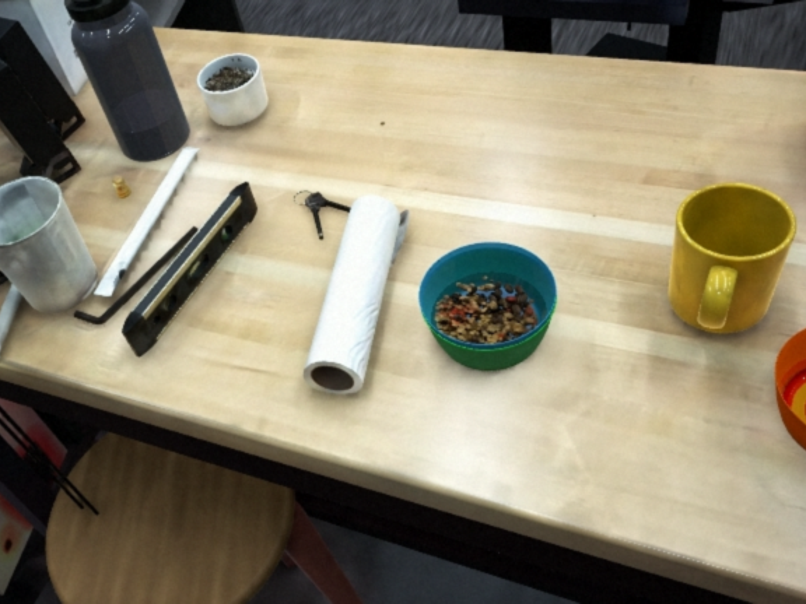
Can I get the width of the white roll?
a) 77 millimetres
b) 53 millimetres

b

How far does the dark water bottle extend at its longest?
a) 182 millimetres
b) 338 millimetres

a

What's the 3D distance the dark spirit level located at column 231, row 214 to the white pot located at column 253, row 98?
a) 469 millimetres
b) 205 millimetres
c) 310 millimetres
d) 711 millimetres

b

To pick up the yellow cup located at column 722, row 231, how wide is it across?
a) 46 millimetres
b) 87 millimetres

b

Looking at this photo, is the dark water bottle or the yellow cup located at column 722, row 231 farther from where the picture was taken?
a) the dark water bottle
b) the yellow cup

a

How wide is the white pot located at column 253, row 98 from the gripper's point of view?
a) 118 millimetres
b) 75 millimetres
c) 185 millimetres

b

